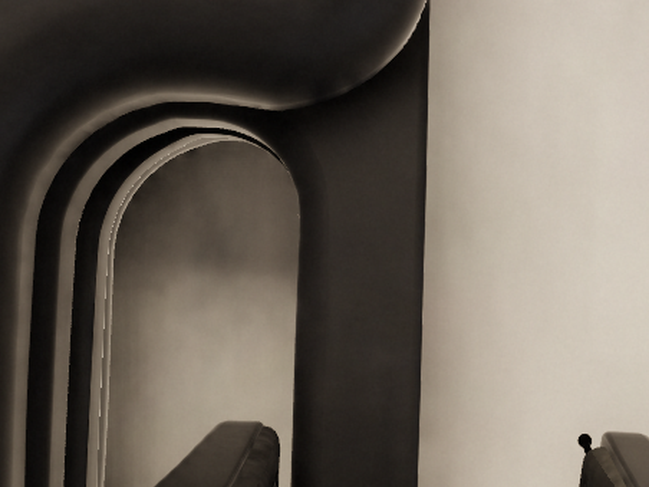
The estimated depth of the point at column 218, row 63 from the camera is 11.5 cm.
Comparing the point at column 372, row 387 and the point at column 180, row 423, the smaller distance from the camera belongs to the point at column 372, row 387.
The vector from the point at column 577, row 470 to the point at column 234, row 237 has a length of 5.6 cm.
The picture puts the point at column 234, row 237 at a depth of 16.7 cm.
